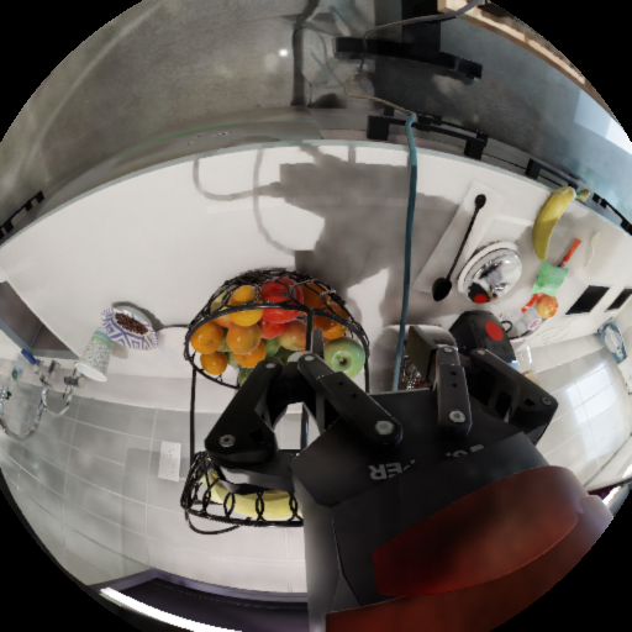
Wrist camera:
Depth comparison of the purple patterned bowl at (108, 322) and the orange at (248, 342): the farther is the purple patterned bowl.
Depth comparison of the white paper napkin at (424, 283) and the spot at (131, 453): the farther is the spot at (131, 453).
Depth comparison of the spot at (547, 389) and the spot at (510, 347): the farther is the spot at (547, 389).
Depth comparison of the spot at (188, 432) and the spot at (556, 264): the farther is the spot at (188, 432).
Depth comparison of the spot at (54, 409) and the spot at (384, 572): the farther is the spot at (54, 409).
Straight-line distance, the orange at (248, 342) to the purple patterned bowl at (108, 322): 36.7 centimeters.
